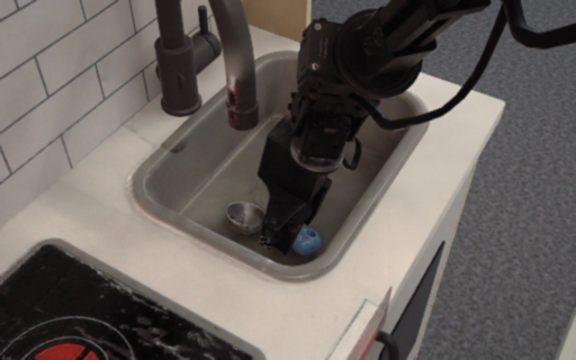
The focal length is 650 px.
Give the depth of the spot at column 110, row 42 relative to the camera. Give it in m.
Approximately 0.517 m.
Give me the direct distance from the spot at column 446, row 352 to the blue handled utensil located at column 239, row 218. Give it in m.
Approximately 0.691 m.
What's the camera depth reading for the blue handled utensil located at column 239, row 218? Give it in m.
Approximately 0.577 m.
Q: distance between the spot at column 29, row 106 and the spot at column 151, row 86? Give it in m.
Approximately 0.137 m.
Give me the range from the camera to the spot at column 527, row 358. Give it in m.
Approximately 1.124 m.
